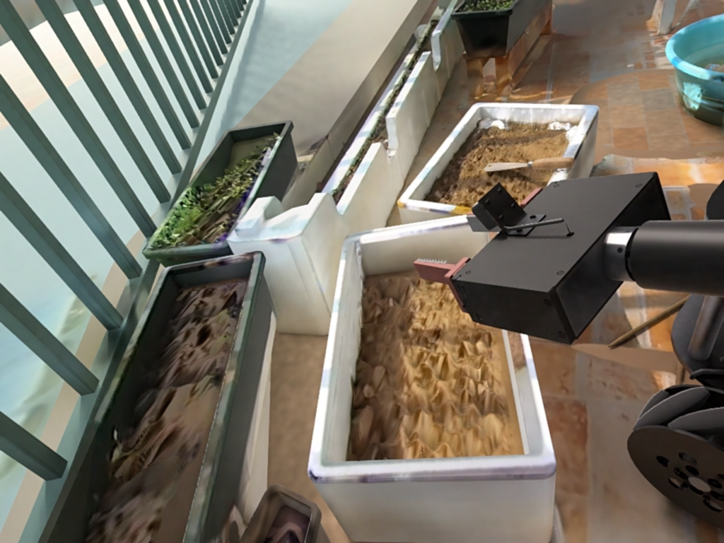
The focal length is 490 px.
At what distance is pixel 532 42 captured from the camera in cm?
145.3

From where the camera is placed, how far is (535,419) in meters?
0.488

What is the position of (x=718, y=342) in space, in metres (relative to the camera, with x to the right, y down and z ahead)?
(0.392, 0.078, 0.537)

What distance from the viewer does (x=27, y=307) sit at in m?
1.036

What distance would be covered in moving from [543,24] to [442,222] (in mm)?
1127

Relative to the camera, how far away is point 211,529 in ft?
1.620

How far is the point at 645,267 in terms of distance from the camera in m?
0.293

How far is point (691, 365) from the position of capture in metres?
0.526

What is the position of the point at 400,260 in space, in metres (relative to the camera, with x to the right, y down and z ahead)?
(0.063, -0.018, 0.794)

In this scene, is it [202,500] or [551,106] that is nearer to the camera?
[202,500]

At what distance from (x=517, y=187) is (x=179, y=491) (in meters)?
0.723

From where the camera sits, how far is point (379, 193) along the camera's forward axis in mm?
1014

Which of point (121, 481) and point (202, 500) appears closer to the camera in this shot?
point (202, 500)

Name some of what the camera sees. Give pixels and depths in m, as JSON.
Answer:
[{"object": "scraper knife", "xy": [553, 162], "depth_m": 0.839}, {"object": "thin brown stick", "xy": [657, 317], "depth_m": 0.730}, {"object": "brown wooden stand", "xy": [474, 84], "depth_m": 1.382}]

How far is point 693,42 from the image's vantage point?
45.12 inches

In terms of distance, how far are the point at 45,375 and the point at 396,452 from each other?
26.11 inches

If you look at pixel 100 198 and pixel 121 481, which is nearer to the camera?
pixel 121 481

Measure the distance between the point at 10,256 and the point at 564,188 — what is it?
132.8cm
